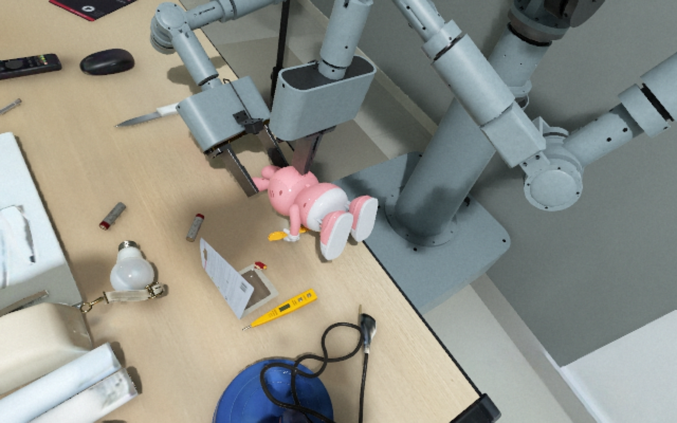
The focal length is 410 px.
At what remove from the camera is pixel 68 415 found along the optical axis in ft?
1.486

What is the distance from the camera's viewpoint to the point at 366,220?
649mm

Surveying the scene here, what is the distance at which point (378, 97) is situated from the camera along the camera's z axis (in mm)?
2333

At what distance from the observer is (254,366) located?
52.8 cm

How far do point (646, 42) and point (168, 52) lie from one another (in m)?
1.032

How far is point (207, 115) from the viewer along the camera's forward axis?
662 mm

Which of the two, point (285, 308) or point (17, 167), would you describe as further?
point (17, 167)

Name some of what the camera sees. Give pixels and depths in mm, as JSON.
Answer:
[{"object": "pink toy", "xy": [319, 210], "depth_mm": 628}, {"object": "white light bulb", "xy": [135, 273], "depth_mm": 554}, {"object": "black cord", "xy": [369, 326], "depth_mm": 608}, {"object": "cream rounded block", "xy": [31, 346], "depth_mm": 456}, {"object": "white round tube", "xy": [116, 387], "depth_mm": 479}]

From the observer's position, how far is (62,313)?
508 mm

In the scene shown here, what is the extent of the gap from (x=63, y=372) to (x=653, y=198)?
4.044 ft

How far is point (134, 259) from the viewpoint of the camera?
566 millimetres

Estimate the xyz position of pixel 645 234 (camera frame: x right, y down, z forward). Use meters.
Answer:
(0.781, 0.058, 1.040)

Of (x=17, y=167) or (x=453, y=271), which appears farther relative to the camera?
(x=453, y=271)

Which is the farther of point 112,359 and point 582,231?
point 582,231

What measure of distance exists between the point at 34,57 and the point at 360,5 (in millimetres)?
735

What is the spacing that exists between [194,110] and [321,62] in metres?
0.244

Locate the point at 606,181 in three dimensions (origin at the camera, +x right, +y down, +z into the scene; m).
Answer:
(0.714, -0.080, 1.088)

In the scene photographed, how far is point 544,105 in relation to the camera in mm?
1182
